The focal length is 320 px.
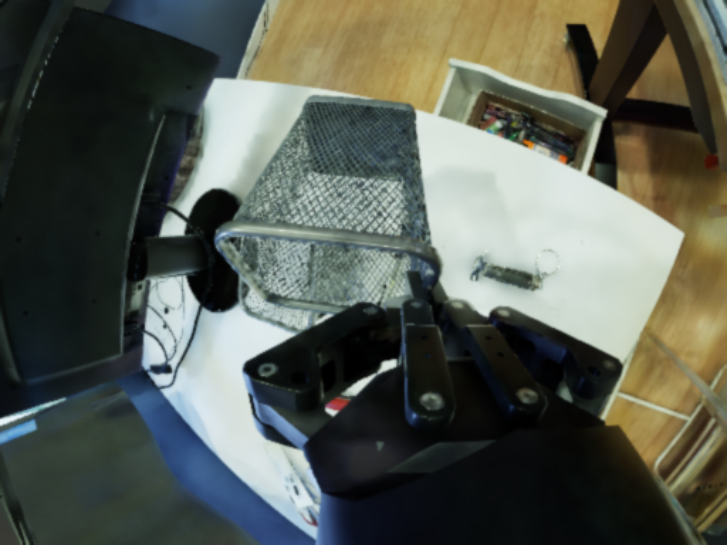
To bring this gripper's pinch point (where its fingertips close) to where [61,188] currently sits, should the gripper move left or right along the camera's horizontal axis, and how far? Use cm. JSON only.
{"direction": "left", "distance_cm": 33.0}

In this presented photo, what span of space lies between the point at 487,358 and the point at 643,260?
27.8 cm

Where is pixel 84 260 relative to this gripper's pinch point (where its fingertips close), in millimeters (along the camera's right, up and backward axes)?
(-354, 23, -99)

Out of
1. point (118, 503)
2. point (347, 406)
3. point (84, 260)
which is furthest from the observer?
point (118, 503)

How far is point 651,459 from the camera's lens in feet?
2.319

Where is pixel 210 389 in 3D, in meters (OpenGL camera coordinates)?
(-0.301, -0.231, -0.547)

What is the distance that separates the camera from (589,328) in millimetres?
256

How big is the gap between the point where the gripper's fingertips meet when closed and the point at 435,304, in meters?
0.038

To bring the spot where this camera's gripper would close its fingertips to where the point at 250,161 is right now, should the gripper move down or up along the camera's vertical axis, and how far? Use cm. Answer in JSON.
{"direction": "up", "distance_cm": 17.5}

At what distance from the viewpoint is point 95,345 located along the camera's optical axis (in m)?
0.340

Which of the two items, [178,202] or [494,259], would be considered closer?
[494,259]

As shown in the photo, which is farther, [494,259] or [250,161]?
[250,161]

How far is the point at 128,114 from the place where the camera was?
23.4cm

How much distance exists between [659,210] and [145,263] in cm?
129.0

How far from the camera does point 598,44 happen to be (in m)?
0.680

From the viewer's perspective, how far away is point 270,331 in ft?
1.459

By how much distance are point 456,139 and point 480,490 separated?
12.78 inches

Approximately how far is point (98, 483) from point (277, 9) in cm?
204.2

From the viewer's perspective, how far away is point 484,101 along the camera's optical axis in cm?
57.5

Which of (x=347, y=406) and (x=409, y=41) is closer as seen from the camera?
(x=347, y=406)

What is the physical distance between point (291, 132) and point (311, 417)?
138 millimetres

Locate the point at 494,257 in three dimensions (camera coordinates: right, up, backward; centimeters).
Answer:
(13.0, 1.5, -29.6)

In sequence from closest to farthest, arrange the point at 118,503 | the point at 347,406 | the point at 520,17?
the point at 347,406 → the point at 118,503 → the point at 520,17

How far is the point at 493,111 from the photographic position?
21.67 inches

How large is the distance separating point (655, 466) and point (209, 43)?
261.8 centimetres

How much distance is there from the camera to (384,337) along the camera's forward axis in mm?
116

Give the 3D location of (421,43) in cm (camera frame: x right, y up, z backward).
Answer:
(22.0, 87.7, -97.9)
